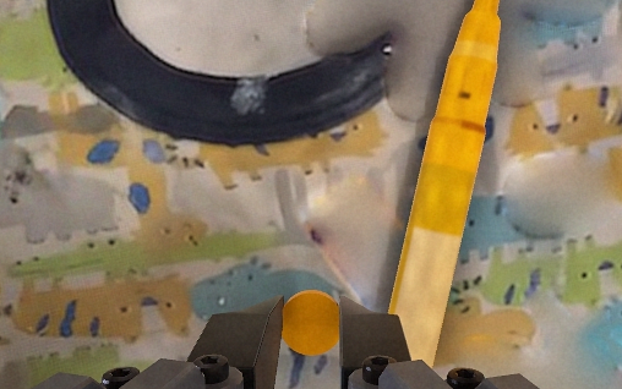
### Report the depth value at the orange disc seen at (300, 322). In cm, please. Round it.
Approximately 16 cm.

### What is the Euclidean distance between the spot at pixel (272, 77) and the yellow marker seen at (462, 122)? In cm, please. Round it.
Approximately 6 cm.

### How far from the orange disc seen at (300, 322) is the spot at pixel (527, 165)? In cm, please. Round it.
Approximately 9 cm.

